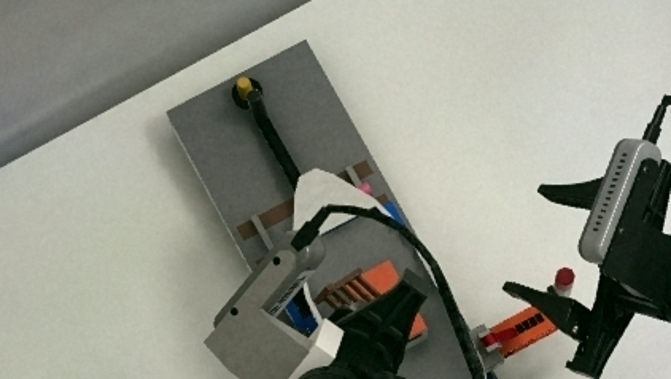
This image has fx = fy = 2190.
is point <544, 375> closer than 1 m to the camera
No

For point <617, 199> and point <492, 32>, which is farther from the camera? Tell me briefly.
It would be point <492, 32>.

Measure point <267, 89> to point <259, 301>, straight line. (in m) A rough figure will do. Tell me briefly.
Straight line: 0.5 m.

